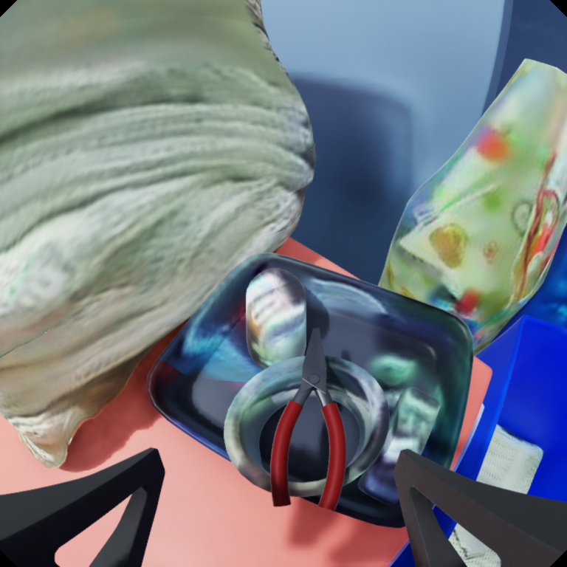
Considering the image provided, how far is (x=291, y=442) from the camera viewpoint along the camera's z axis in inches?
6.96

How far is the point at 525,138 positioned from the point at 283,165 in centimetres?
28.0

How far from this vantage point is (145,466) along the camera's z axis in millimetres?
66

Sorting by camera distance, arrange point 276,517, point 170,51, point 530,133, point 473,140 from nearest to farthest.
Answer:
point 170,51 → point 276,517 → point 530,133 → point 473,140

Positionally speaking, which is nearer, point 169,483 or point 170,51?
point 170,51

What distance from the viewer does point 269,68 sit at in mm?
178

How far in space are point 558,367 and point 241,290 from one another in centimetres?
50.9

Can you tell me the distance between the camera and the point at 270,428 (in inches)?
7.21

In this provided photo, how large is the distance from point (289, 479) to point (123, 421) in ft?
0.494

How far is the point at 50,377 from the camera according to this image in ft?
0.407

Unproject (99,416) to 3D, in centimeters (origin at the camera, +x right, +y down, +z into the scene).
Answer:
(-16.9, 12.2, 18.4)

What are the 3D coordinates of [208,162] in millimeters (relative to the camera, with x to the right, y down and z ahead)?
(-56, -90, 180)

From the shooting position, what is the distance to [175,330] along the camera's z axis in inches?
9.82

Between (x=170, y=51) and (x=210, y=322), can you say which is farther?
(x=210, y=322)

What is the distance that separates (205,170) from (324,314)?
6.34 inches

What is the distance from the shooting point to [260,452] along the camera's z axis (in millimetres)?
172

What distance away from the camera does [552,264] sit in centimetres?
26.6
